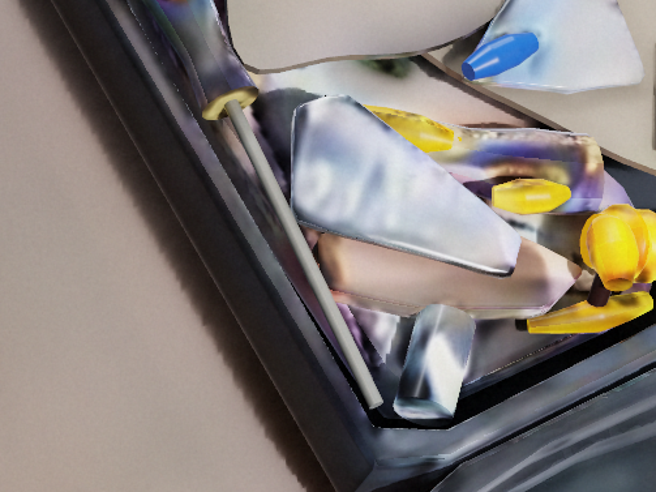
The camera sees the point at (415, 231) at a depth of 65.8 centimeters.
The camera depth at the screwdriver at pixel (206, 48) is 66.5 centimeters.
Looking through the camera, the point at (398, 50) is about 68.4 centimeters away.
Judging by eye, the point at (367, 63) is 69.7 centimeters from the camera.
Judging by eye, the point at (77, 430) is 66.1 centimeters from the camera.
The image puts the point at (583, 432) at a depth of 65.8 centimeters.
